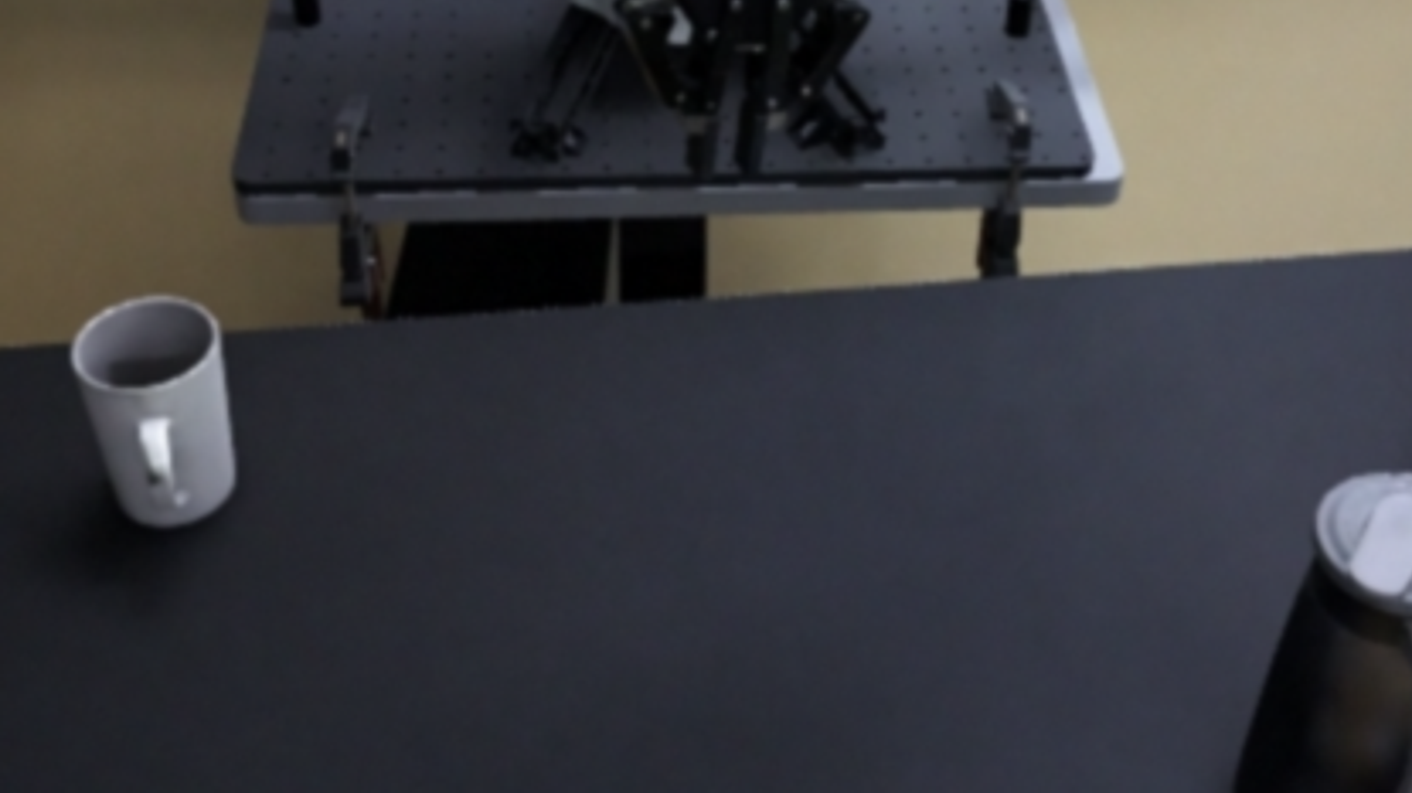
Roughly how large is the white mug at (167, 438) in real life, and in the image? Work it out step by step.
Actual size: about 14.6 cm
Edges: (133, 299), (189, 523)
Size in pixels = sqrt((189 - 133)^2 + (523 - 299)^2) = 231 px
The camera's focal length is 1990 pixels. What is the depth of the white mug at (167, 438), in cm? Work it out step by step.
Depth = focal length * actual size / size in pixels = 1990 * 14.6 / 231 = 125.8 cm
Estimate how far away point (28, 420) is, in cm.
131.7
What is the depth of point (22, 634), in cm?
118.0
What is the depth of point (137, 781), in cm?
110.7
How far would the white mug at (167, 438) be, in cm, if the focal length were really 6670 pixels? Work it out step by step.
Depth = focal length * actual size / size in pixels = 6670 * 14.6 / 231 = 421.6 cm
